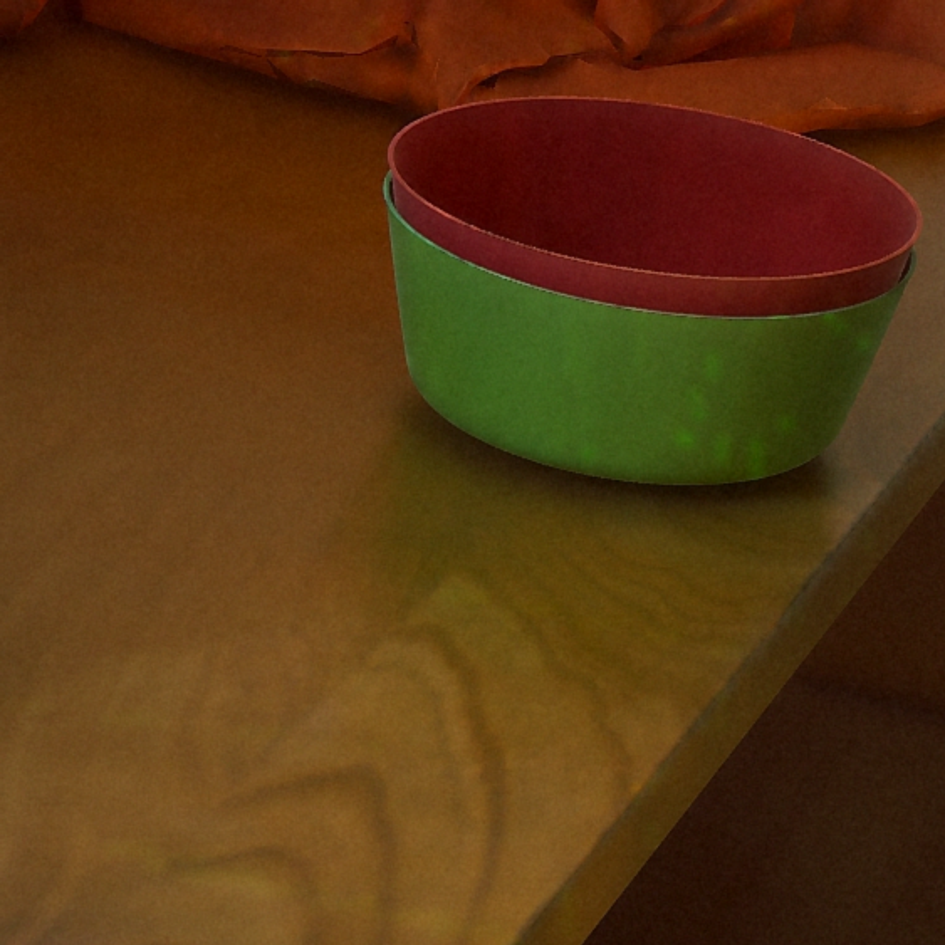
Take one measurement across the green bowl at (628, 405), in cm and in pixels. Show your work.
Real size ≈ 10.3 cm
Opposite edges: (399, 309), (866, 378)
Size in pixels = √((866 − 399)² + (378 − 309)²) = 472 px
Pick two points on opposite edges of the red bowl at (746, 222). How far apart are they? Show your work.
Real size ≈ 11.8 cm
Opposite edges: (391, 168), (912, 243)
Size in pixels = √((912 − 391)² + (243 − 168)²) = 526 px
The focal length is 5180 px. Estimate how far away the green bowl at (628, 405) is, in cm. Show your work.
Depth = focal length × real size / size in pixels = 5180 × 10.3 / 472 = 113.0 cm
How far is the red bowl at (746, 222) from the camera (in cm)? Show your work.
Depth = focal length × real size / size in pixels = 5180 × 11.8 / 526 = 116.2 cm
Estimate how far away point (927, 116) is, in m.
1.394
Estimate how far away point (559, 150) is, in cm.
119.6
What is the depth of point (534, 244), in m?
1.197
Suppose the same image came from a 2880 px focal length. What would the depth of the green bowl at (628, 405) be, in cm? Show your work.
Depth = focal length × real size / size in pixels = 2880 × 10.3 / 472 = 62.8 cm
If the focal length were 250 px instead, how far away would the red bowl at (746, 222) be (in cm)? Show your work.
Depth = focal length × real size / size in pixels = 250 × 11.8 / 526 = 5.6 cm
